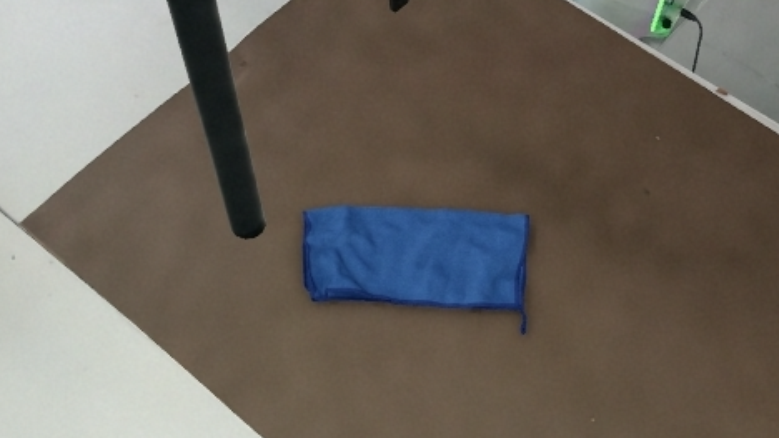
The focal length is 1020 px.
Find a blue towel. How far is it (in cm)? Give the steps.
Pixel: (358, 267)
Edges: (303, 255), (525, 274)
Apparent size = √((525 − 303)² + (274 − 255)²) = 223 px
Actual size ≈ 28.8 cm
Depth = focal length × actual size ÷ apparent size = 1020 × 28.8 ÷ 223 = 131.7 cm
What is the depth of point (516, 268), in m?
1.33
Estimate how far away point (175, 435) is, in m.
1.23
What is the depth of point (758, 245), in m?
1.35
